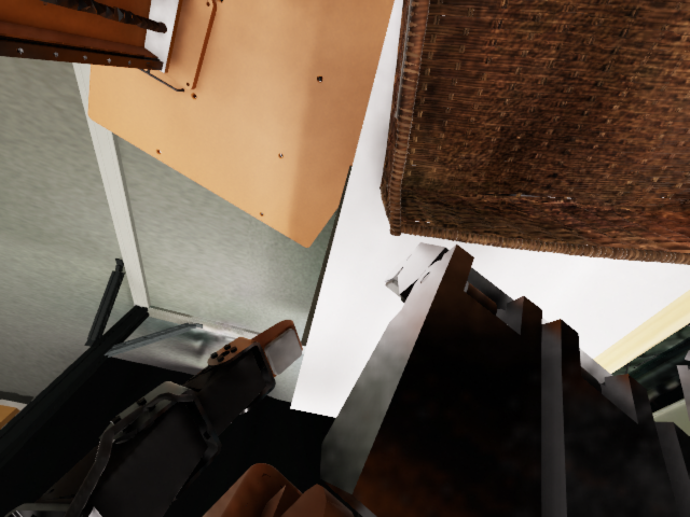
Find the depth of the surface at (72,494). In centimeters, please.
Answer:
8.8
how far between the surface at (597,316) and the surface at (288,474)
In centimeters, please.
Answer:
183.8
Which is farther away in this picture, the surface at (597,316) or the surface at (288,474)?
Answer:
surface at (288,474)
